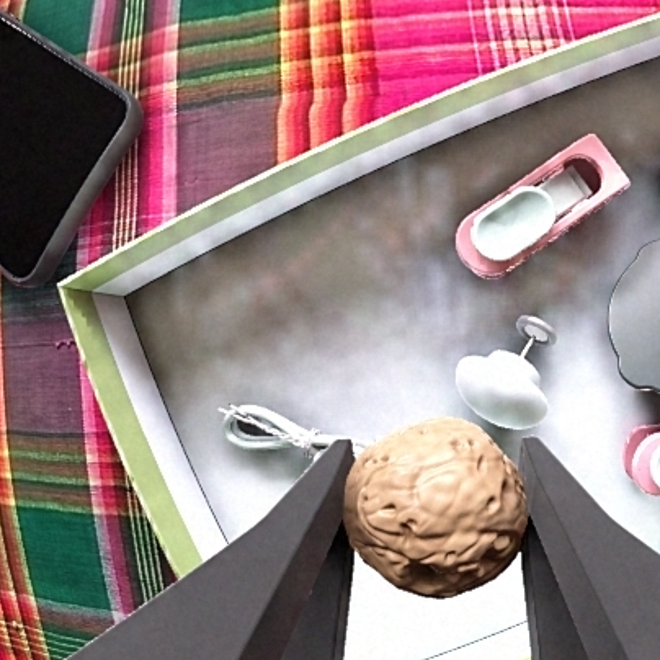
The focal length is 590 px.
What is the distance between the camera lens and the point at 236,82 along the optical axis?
184mm

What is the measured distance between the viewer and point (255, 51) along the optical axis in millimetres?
183

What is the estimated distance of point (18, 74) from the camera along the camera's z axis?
0.192 m

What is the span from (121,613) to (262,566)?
160mm

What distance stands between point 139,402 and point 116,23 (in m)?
0.142

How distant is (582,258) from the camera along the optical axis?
0.159 metres

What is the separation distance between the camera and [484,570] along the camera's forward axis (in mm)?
88

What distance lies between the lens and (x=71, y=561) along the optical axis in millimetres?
193

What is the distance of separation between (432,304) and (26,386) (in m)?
0.148

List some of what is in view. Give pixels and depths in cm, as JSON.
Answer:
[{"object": "phone", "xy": [30, 157], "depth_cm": 18.8}, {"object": "white mushroom-shaped knob", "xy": [521, 402], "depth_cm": 13.7}, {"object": "brown walnut", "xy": [423, 494], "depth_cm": 8.7}]

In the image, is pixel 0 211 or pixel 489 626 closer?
pixel 489 626

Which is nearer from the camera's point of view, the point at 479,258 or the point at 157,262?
the point at 479,258

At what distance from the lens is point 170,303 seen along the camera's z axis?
18.3 centimetres

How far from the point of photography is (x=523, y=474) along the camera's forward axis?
0.099m

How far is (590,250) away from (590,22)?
0.262ft

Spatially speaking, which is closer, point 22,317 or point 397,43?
point 397,43

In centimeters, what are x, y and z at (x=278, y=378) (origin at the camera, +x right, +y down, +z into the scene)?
(-1.6, 1.4, 17.6)

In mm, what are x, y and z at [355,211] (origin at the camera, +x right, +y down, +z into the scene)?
(7, -35, 172)
